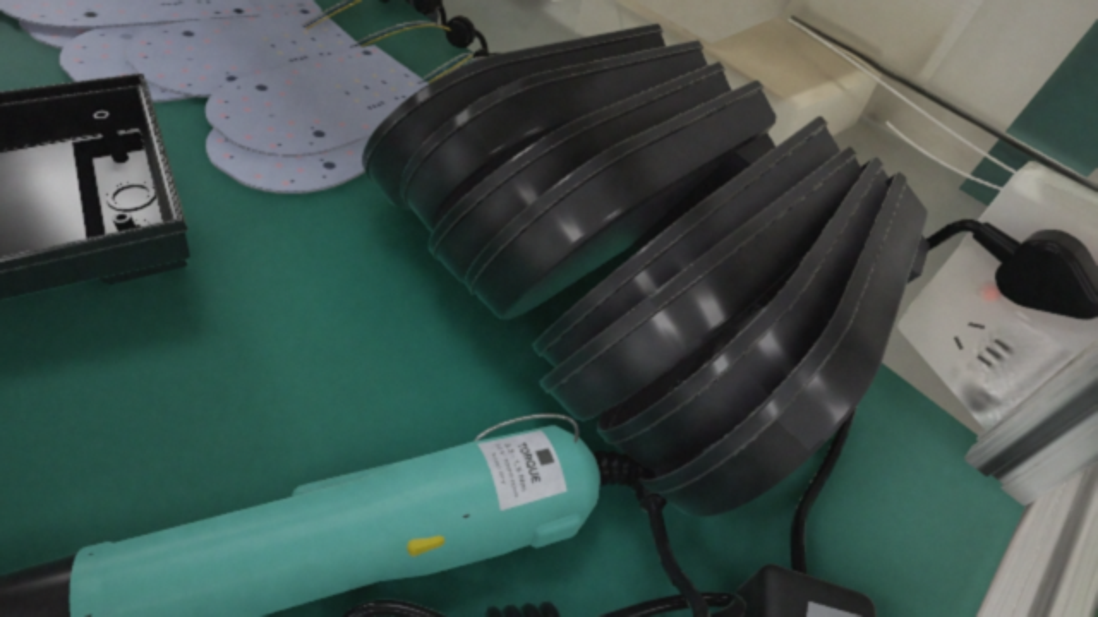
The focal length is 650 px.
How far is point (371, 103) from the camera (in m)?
0.447
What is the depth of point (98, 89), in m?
0.318
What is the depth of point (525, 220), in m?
0.265
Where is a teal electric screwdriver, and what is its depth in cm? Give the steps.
Position in the image: (299, 545)
Edges: (286, 498), (316, 599)
Apparent size = √((316 − 286)² + (599 − 498)²) = 105 px
True size ≈ 3.4 cm
Depth = focal length × true size ÷ apparent size = 650 × 3.4 ÷ 105 = 21.0 cm
